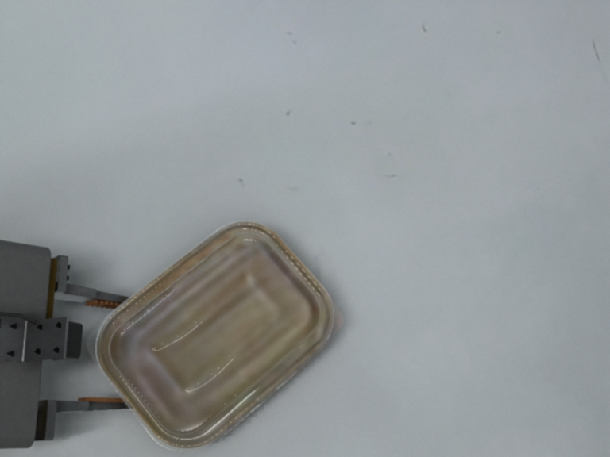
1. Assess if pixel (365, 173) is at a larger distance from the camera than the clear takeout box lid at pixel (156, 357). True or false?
true
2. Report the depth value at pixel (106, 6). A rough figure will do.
That's 66 cm.
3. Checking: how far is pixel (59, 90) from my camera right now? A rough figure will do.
63 cm or so.
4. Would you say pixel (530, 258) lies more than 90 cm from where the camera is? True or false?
false
